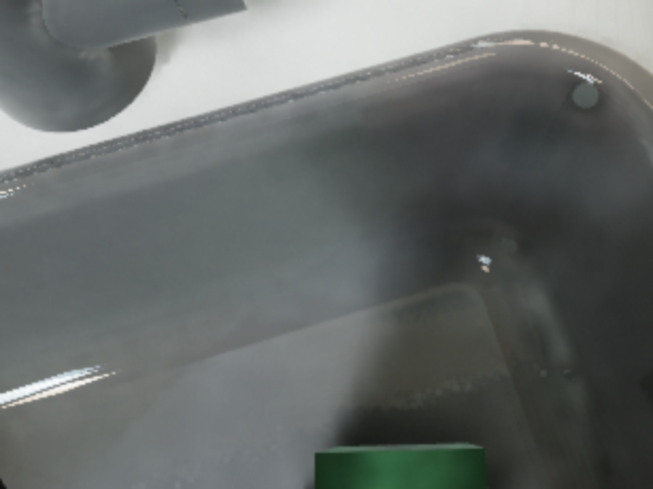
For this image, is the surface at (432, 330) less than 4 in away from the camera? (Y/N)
N

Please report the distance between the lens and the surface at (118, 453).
6.9 in

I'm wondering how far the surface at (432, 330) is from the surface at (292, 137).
2.9 in

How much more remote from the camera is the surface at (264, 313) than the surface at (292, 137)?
2.0 in

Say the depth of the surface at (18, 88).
4.7 in

